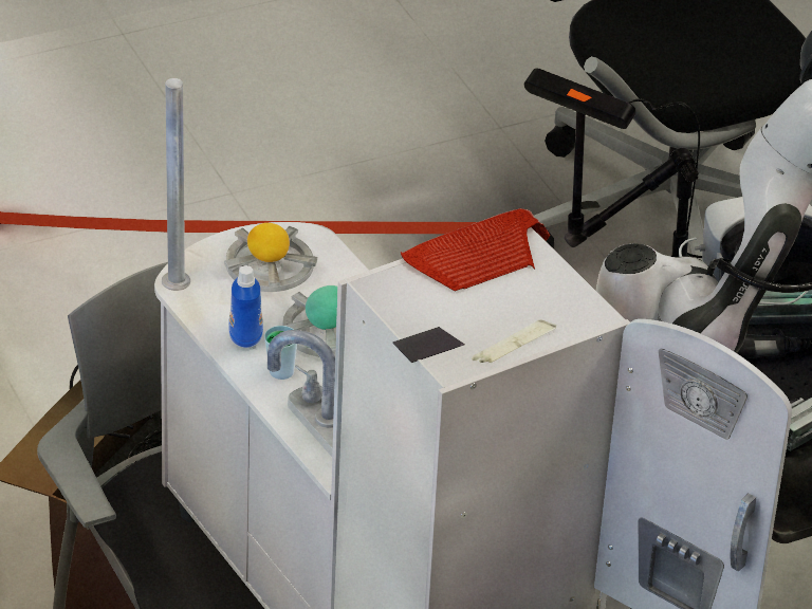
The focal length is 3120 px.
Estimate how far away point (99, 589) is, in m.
5.17
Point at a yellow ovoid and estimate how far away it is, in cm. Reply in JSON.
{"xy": [276, 247], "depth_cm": 464.7}
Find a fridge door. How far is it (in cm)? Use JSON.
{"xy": [661, 481], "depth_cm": 412.2}
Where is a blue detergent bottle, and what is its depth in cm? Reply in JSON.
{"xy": [244, 336], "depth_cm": 452.1}
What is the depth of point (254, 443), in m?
4.51
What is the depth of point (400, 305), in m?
4.04
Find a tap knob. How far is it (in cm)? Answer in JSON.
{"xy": [313, 387], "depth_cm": 441.8}
